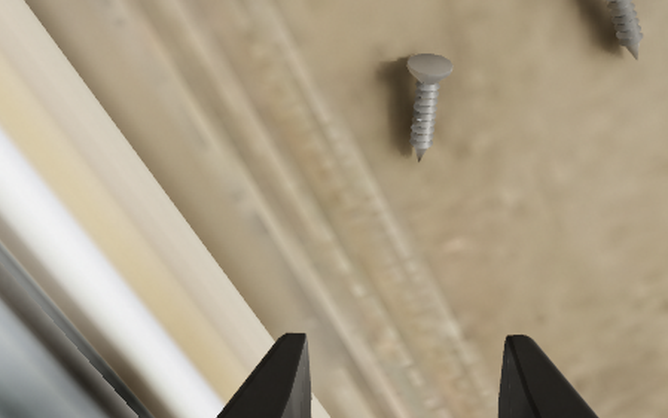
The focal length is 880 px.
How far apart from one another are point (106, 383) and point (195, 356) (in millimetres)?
19

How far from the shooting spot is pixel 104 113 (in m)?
0.157

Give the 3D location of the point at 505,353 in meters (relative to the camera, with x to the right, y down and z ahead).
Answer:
(0.021, 0.018, 0.107)

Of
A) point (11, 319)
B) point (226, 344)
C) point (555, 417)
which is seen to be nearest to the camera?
point (555, 417)

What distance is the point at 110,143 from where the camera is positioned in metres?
0.155

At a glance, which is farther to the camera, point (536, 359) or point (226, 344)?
point (226, 344)

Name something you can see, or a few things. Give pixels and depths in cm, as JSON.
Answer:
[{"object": "screw", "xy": [421, 137], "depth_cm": 15.2}]

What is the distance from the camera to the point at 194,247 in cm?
16.6

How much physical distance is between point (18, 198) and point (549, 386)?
0.078m

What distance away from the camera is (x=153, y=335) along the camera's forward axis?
142 mm

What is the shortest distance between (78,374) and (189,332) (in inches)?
0.89

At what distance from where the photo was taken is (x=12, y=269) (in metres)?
0.121

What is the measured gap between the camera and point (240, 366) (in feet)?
0.535

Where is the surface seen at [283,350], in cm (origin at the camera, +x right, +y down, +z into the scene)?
(-0.6, 1.6, 10.2)

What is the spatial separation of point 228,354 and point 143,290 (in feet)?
0.079

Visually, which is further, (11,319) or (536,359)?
(11,319)

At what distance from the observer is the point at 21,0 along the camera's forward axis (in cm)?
14.8

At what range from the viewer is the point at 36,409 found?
0.454 ft
